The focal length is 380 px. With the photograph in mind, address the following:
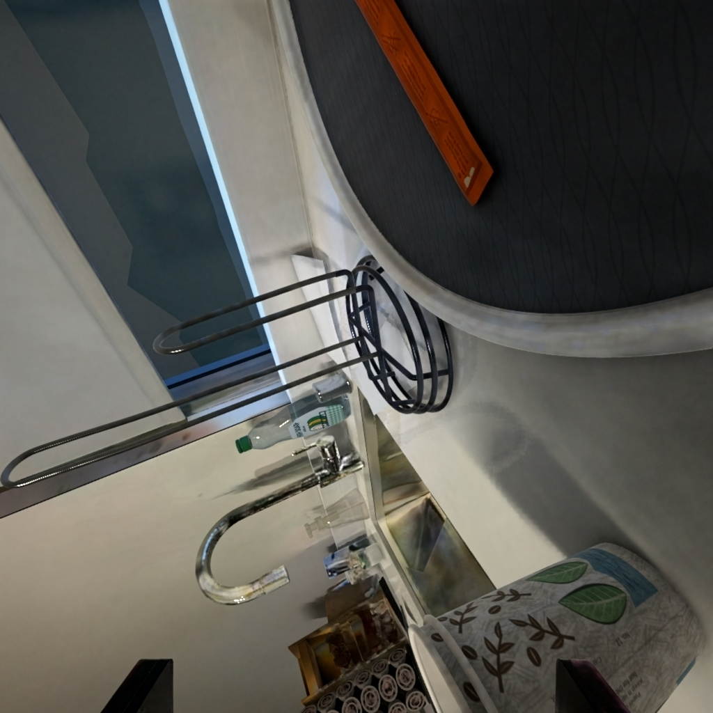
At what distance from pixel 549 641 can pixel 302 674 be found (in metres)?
1.51

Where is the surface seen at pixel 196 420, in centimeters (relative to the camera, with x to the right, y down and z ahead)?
(-13.2, 5.3, 31.0)

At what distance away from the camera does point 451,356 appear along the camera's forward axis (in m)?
0.30

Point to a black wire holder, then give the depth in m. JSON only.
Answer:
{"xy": [374, 319], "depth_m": 0.326}

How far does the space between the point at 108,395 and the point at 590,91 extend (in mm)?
756

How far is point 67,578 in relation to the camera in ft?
2.58

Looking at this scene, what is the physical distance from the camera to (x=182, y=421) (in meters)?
0.76

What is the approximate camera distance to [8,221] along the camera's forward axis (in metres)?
0.47

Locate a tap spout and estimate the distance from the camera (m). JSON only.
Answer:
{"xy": [234, 597], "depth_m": 0.635}

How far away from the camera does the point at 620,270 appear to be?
13.5 cm

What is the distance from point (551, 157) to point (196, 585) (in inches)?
47.69

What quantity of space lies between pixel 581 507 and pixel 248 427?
2.117 feet

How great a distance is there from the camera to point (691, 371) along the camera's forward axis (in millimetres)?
143

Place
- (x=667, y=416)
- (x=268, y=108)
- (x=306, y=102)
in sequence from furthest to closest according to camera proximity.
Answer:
1. (x=268, y=108)
2. (x=306, y=102)
3. (x=667, y=416)

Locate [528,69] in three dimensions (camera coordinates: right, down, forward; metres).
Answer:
(0.064, -0.107, 0.140)

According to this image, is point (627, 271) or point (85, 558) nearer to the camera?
point (627, 271)

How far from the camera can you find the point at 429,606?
870 mm

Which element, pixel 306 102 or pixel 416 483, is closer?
pixel 306 102

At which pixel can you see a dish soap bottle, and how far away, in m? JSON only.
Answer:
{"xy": [313, 413], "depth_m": 0.711}

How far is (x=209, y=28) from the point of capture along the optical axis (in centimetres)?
39.2
